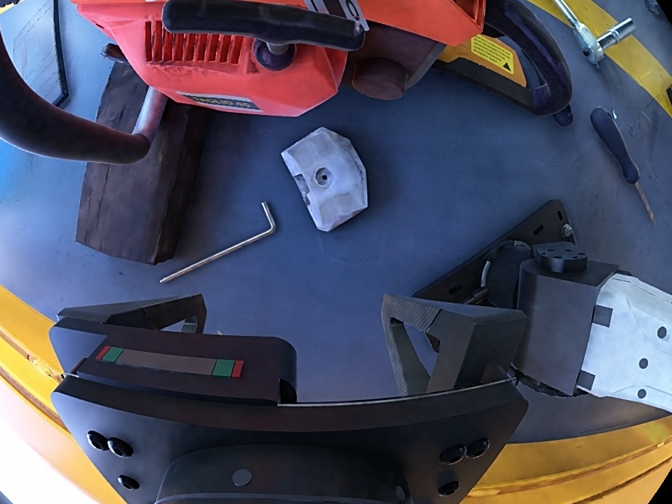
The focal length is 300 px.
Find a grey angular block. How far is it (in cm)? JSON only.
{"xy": [324, 160], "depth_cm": 24.2}
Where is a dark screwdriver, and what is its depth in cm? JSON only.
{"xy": [611, 132], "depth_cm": 18.9}
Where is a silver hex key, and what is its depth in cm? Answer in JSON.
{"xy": [214, 257], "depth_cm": 28.4}
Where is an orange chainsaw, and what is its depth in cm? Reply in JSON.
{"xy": [194, 62], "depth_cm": 13.2}
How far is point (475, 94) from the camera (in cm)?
23.6
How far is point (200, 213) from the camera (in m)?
0.28
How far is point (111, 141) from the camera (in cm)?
14.2
